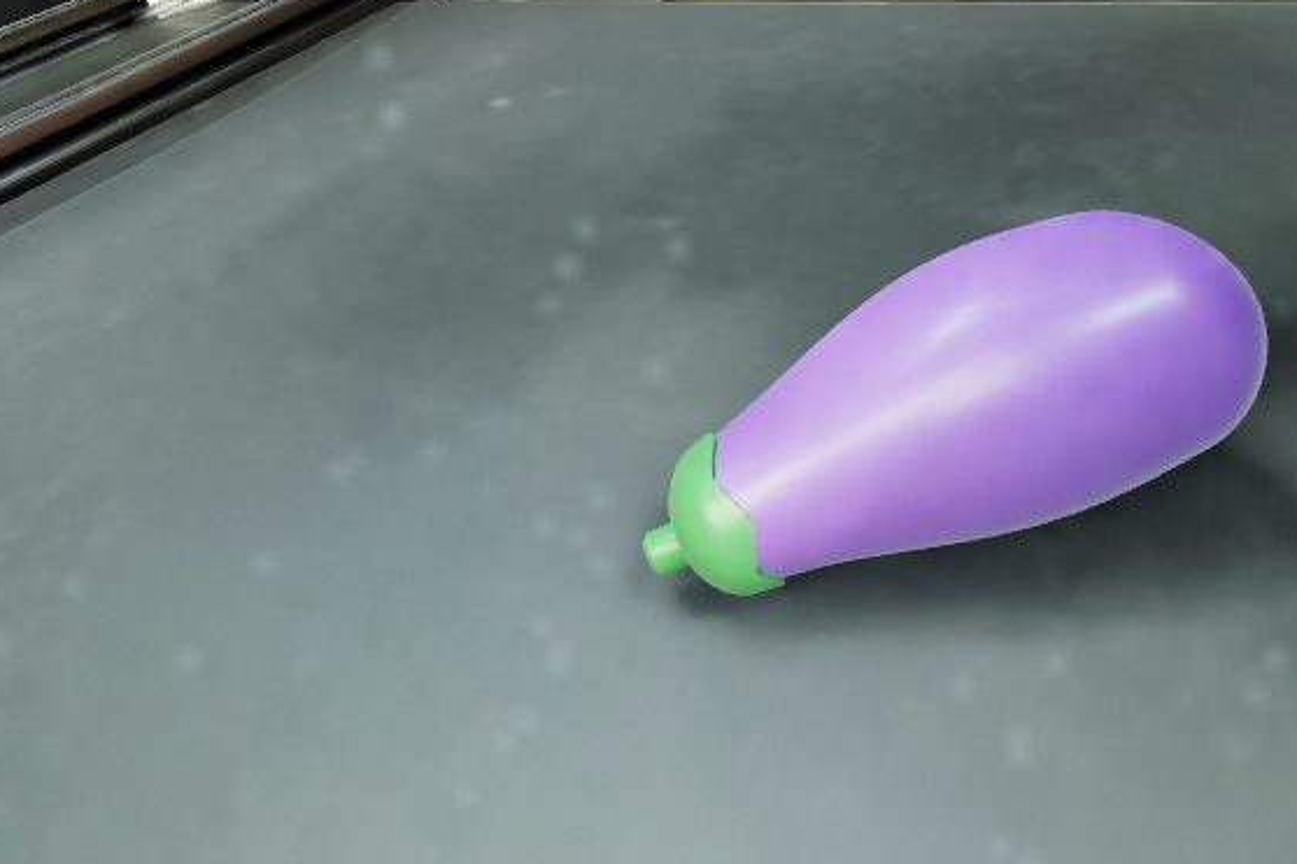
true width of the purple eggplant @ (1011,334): 1.3 in.
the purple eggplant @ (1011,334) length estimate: 2.7 in.
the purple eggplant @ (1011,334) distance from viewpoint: 3.8 in.
